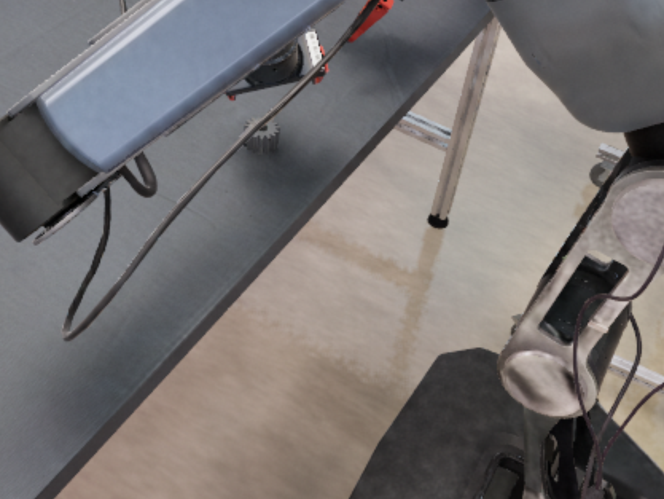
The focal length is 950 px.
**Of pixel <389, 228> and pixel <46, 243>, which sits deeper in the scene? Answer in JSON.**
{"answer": "pixel <389, 228>"}

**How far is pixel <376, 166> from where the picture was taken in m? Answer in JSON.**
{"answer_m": 2.535}

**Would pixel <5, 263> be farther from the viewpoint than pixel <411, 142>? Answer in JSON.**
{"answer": false}

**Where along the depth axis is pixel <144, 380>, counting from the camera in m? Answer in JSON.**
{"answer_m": 0.894}

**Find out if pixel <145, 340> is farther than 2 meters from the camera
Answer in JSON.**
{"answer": false}

